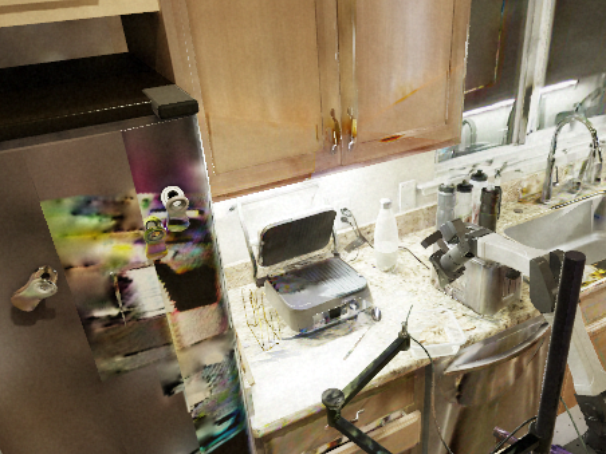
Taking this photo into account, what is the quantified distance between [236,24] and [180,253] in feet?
2.050

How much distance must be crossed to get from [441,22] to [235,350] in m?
1.061

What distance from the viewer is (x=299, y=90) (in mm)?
1292

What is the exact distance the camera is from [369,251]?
1.963m

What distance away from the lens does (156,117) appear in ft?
2.458

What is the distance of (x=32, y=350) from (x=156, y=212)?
0.279m

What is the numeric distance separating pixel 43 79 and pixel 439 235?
3.582 feet

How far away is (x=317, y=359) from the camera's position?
56.66 inches

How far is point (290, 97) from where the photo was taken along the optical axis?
4.225ft

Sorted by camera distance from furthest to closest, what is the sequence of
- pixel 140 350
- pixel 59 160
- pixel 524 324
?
1. pixel 524 324
2. pixel 140 350
3. pixel 59 160

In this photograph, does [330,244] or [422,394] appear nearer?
[422,394]

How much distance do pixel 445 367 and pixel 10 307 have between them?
1.204 metres

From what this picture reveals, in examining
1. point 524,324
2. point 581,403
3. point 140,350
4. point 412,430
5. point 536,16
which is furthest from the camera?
point 536,16

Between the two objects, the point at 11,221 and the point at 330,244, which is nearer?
the point at 11,221

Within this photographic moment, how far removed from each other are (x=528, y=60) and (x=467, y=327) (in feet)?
4.104

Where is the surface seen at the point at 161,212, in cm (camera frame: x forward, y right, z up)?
(76.9, -21.9, 2.3)

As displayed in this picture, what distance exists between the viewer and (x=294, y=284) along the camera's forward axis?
5.352 ft

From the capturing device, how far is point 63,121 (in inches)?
28.43

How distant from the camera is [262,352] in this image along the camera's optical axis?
1.483 m

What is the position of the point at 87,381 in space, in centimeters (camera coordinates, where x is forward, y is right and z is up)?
(81.1, -35.1, -25.1)

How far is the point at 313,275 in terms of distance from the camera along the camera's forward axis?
5.482ft

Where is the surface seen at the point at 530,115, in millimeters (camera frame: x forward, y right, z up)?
(2218, 1018, 498)

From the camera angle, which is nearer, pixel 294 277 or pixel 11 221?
pixel 11 221
